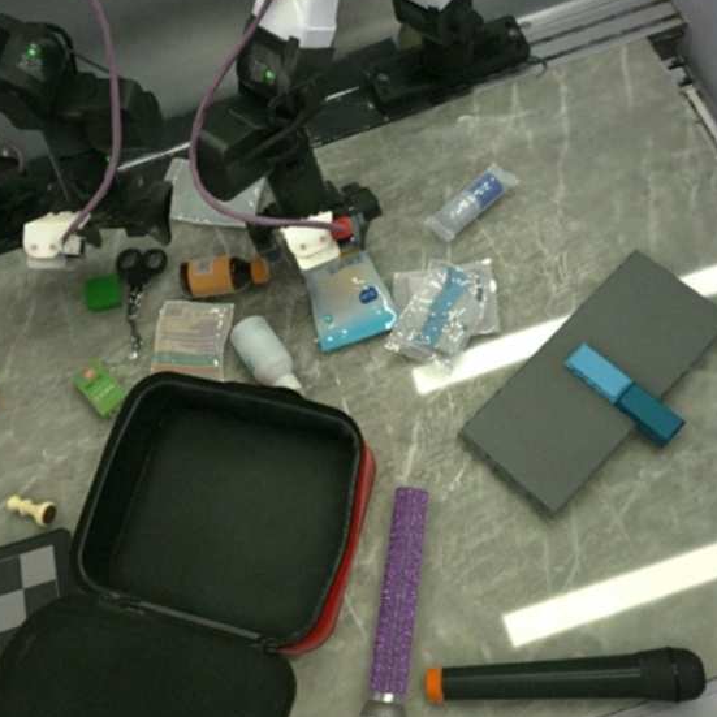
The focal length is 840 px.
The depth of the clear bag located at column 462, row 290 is 0.920 metres.
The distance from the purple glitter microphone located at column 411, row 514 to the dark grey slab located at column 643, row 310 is 0.329 metres.
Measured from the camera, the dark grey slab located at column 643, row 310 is 0.888 metres away.
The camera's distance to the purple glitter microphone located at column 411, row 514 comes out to 0.832 metres.
